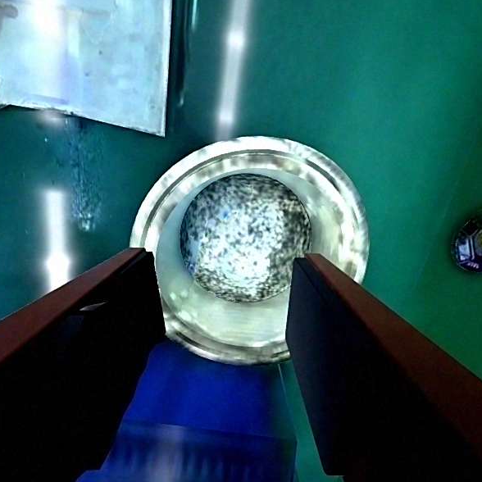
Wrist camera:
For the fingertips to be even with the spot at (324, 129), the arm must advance 9.1 centimetres.
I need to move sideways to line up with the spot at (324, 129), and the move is 5.2 centimetres to the right.
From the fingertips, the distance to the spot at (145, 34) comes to 14.1 centimetres.
